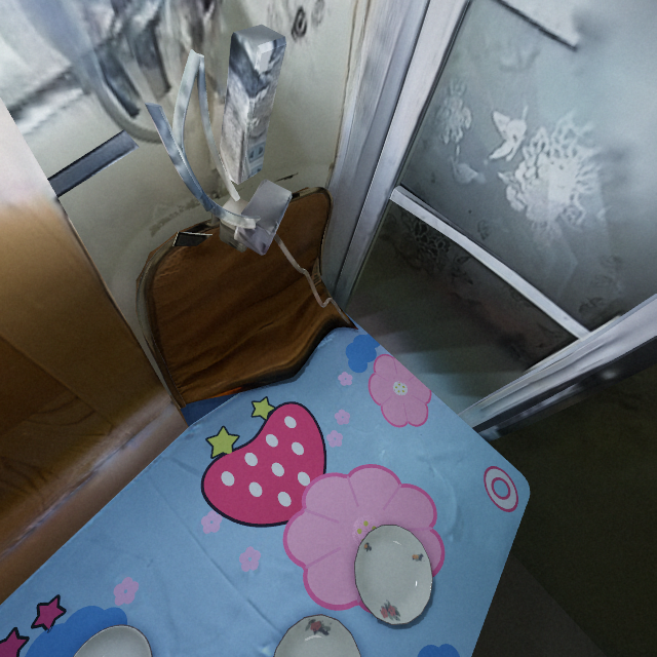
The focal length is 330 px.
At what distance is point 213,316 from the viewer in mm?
546

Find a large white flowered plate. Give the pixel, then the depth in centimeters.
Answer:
(407, 593), 47.2 centimeters

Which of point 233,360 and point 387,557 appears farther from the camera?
point 233,360

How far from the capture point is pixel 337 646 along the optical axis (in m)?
0.429

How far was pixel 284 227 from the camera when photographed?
54.1cm

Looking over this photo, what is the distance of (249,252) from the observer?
1.659ft

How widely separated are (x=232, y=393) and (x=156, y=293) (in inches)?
9.09

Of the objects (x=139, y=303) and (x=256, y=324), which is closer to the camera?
(x=139, y=303)

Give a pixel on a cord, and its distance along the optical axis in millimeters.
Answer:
[308,278], 461 millimeters

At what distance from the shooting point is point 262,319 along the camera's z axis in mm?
632

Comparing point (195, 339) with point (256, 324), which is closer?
point (195, 339)

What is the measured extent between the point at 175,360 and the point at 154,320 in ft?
0.295

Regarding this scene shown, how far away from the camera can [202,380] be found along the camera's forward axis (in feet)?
1.854

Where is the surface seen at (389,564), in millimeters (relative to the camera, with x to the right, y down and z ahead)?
(90, 345, 488)

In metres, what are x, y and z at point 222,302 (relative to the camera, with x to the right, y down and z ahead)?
(-0.175, -0.043, 0.547)

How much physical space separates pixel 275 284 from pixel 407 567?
0.508m

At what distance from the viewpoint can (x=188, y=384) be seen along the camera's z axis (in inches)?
21.93

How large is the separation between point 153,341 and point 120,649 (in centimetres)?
37.0

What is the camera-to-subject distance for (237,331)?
59.5cm
